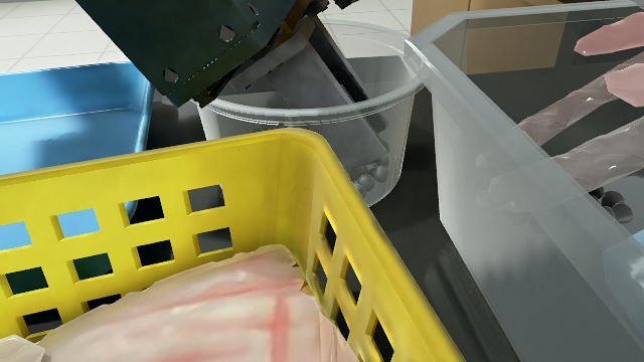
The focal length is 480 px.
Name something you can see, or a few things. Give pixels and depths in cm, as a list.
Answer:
- yellow basket [301,192]: 14.7 cm

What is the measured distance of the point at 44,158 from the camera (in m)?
0.275

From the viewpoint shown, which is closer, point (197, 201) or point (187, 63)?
point (187, 63)

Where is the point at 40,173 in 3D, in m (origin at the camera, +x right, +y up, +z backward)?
(-0.075, 0.002, -0.130)

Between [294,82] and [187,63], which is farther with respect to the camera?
[294,82]

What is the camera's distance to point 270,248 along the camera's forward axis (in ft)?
0.508

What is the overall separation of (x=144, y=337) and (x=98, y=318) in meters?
0.023

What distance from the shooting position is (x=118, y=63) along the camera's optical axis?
0.318 m

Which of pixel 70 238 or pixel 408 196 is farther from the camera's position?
pixel 408 196

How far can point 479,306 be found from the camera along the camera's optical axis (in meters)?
0.184

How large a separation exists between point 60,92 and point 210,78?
0.203 m

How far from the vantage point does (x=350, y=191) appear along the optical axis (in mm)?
119

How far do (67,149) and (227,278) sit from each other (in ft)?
0.624

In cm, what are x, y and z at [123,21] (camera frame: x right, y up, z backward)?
(-6.4, 5.2, -15.7)

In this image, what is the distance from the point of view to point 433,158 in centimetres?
27.0

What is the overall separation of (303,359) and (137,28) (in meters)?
0.116

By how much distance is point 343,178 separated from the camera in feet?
0.406

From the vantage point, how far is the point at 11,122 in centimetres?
31.2
